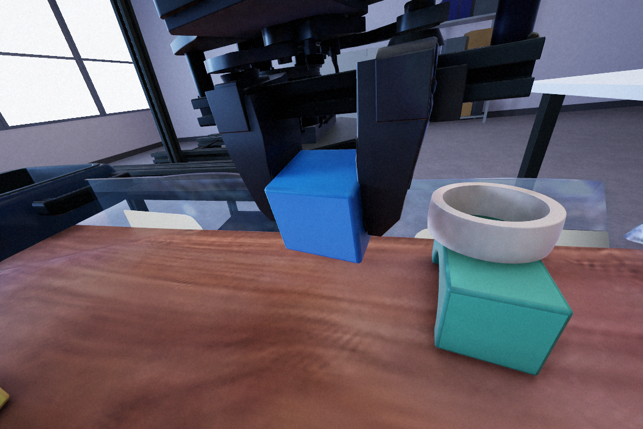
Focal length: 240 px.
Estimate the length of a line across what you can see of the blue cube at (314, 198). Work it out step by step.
Actual size ≈ 4.1 cm
Edges: (306, 150), (325, 256)
Apparent size = sqrt((325 - 306)^2 + (256 - 150)^2) = 108 px
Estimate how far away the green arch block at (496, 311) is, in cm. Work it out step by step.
Actual size ≈ 3.5 cm
Edges: (487, 362), (506, 263)
Apparent size = sqrt((506 - 487)^2 + (362 - 263)^2) = 101 px
Distance = focal length * actual size / apparent size = 240 * 3.5 / 101 = 8.3 cm
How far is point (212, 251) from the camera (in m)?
0.170
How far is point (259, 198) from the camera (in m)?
0.092
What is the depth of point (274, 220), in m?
0.096
